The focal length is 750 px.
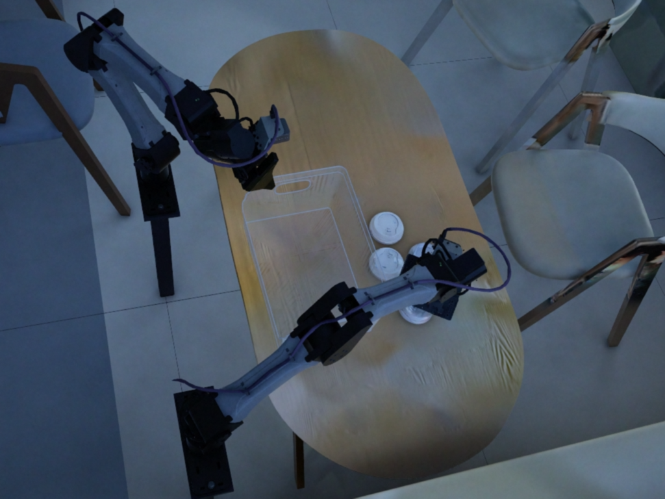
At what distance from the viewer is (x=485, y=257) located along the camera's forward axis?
5.792 ft

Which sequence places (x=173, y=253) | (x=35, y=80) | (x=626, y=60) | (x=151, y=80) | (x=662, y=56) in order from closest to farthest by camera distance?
(x=151, y=80) → (x=35, y=80) → (x=173, y=253) → (x=662, y=56) → (x=626, y=60)

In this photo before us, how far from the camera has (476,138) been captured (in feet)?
8.88

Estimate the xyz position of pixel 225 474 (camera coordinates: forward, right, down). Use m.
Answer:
(1.419, -0.203, 0.426)

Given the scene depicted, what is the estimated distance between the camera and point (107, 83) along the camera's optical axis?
148.3cm

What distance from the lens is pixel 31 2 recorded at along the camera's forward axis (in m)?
2.70

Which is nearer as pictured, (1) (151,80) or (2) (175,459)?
(1) (151,80)

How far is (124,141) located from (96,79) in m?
1.00

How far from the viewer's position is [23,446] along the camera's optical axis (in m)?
1.97

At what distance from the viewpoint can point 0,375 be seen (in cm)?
205.1

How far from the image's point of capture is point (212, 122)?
1408mm

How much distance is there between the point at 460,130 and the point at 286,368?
1641 mm

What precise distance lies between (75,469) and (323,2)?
75.69 inches

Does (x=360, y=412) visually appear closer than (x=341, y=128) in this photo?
Yes

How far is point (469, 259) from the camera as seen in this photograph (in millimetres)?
1447

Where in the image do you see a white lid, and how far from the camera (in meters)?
(384, 223), 1.744 meters

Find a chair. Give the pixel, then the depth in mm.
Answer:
(564, 28), 2430 mm

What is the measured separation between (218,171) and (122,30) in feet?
1.49

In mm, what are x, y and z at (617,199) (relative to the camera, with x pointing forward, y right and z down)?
(2117, 804, -142)
